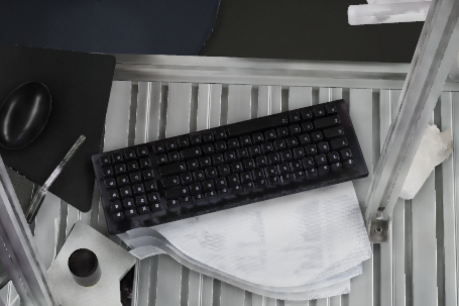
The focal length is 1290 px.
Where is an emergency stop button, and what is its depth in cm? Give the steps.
Pixel: (91, 264)
Edges: (56, 258), (133, 299)
Span in the image = sqrt((133 - 56)^2 + (299 - 258)^2) = 87 px
Actual span ≈ 10.7 cm
Depth = focal length * actual span / span in the image = 1290 * 10.7 / 87 = 158.7 cm
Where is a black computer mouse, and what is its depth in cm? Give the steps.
Pixel: (28, 101)
Edges: (2, 146), (44, 83)
Span in the image = sqrt((44 - 2)^2 + (146 - 83)^2) = 76 px
Actual span ≈ 9.9 cm
Depth = focal length * actual span / span in the image = 1290 * 9.9 / 76 = 168.0 cm
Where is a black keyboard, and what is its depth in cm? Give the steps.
Pixel: (176, 179)
Edges: (99, 195), (357, 136)
Span in the image = sqrt((357 - 99)^2 + (195 - 136)^2) = 265 px
Actual span ≈ 33.9 cm
Depth = focal length * actual span / span in the image = 1290 * 33.9 / 265 = 165.0 cm
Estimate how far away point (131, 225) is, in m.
1.608
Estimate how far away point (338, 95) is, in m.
1.696
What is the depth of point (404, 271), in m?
1.609
